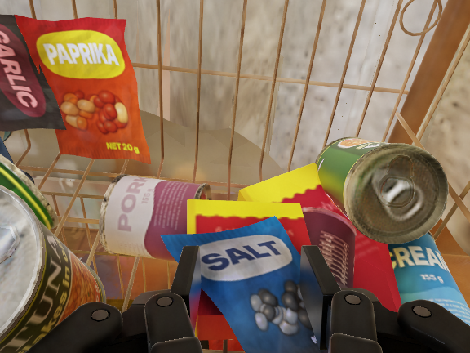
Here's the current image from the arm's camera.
How far forward along the gripper's pointing direction does the copper-brown wire rack at 423,87 sit relative to the gripper's fingertips? A rough figure will do.
Something like 14 centimeters.
Could you tell me how far to the left or right the copper-brown wire rack at 423,87 is from the fingers? A rough figure will do.
Roughly 14 centimeters to the right for the copper-brown wire rack at 423,87.
Would the gripper still be short of the spot at pixel 96,105 after advancing 20 centimeters in the direction it points?
No.
Is the spot at pixel 139,197 less than 4 centimeters from where the fingers end?
No.
